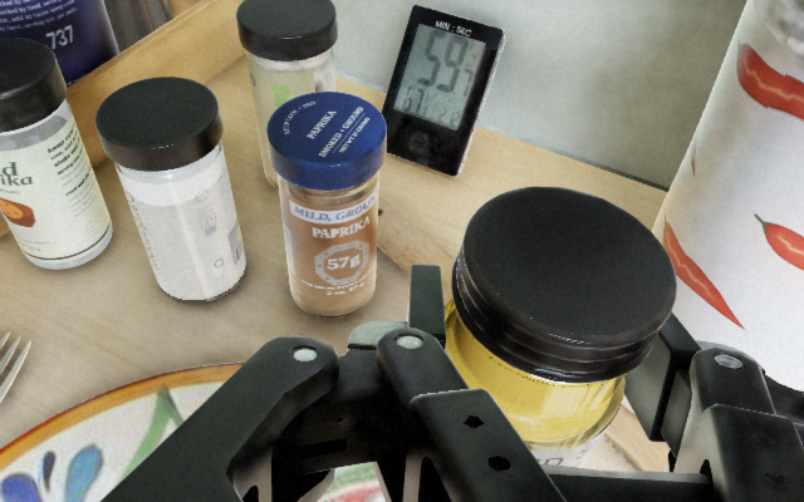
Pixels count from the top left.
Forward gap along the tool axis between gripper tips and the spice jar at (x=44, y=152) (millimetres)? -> 151 millimetres
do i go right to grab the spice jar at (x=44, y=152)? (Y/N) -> N
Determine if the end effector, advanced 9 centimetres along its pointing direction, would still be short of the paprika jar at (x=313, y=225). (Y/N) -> Y
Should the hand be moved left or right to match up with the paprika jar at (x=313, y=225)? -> left
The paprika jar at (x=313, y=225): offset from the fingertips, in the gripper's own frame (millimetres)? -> 69 millimetres to the left, 23 millimetres down, 125 millimetres forward
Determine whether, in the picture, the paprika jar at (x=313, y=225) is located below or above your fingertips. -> above
